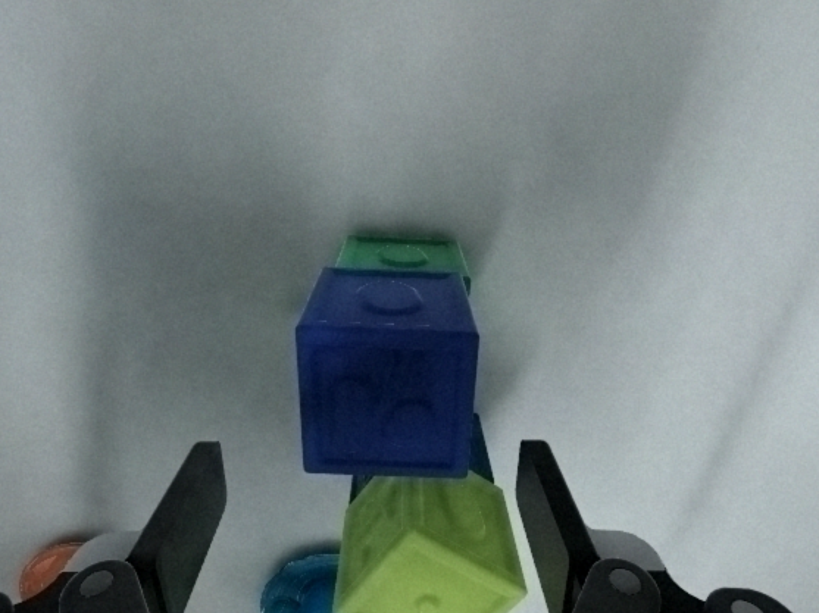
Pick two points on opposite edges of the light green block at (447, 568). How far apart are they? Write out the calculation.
True span ≈ 7.5 cm
Endpoints: (339, 554), (524, 579)
Span in pixels = sqrt((524 - 339)^2 + (579 - 554)^2) = 187 px
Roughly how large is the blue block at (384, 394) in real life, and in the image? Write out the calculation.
True span ≈ 7.3 cm
Endpoints: (382, 476), (389, 269)
Span in pixels = sqrt((389 - 382)^2 + (476 - 269)^2) = 207 px
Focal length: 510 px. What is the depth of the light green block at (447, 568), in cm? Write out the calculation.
Depth = focal length * true span / span in pixels = 510 * 7.5 / 187 = 20.5 cm
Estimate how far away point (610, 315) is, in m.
0.261
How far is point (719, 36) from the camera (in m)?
0.214
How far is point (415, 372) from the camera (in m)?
0.153
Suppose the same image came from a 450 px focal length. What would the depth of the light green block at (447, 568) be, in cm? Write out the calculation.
Depth = focal length * true span / span in pixels = 450 * 7.5 / 187 = 18.0 cm
